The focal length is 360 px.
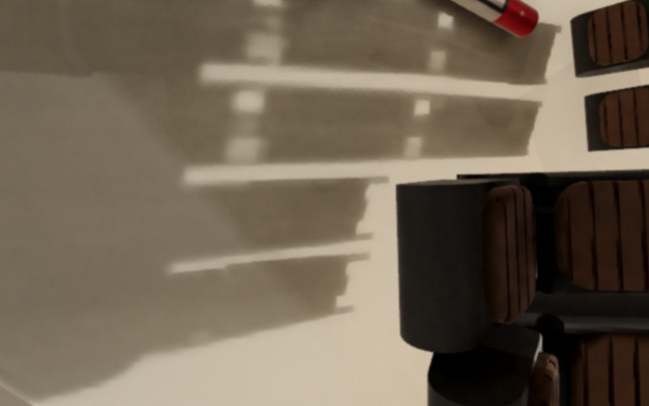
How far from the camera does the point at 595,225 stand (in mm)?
50

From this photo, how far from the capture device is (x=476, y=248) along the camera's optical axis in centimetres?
4.1

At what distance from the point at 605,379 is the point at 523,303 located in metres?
0.02

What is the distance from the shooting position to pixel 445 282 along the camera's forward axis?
0.04 meters

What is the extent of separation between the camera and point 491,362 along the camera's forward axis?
0.04 meters

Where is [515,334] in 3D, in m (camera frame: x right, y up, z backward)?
(0.030, -0.020, -0.052)

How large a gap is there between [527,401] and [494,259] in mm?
17

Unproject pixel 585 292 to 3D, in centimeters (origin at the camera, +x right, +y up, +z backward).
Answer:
(4.4, -1.5, -5.4)

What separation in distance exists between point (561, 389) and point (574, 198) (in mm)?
32

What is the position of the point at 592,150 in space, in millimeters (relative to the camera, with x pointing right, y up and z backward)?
(92, 18, -103)

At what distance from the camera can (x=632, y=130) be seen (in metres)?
0.09

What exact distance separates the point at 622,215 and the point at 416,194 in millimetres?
37

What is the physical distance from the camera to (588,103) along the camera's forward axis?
10.2 centimetres

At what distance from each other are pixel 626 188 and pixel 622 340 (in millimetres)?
24

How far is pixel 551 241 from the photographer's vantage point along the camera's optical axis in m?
0.06

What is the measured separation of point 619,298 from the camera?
2.39 inches

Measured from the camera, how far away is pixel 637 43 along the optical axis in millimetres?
84
